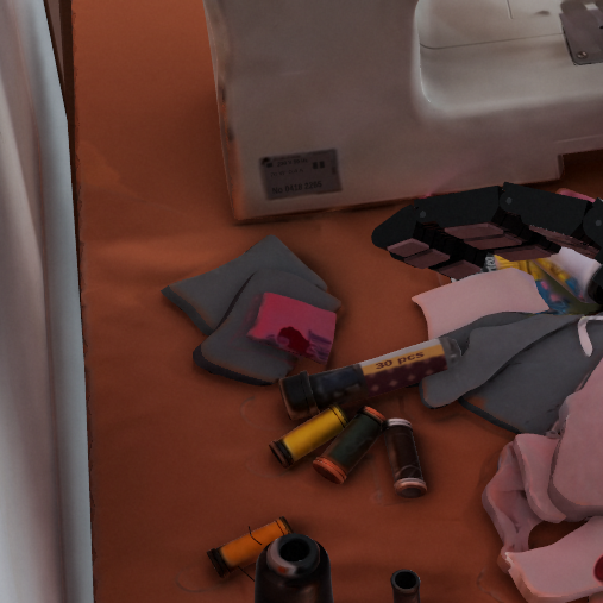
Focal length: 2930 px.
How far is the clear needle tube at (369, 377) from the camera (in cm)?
200.4
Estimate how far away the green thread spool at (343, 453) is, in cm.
203.4
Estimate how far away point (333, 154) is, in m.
2.07
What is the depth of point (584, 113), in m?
2.10
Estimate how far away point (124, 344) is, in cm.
204.0
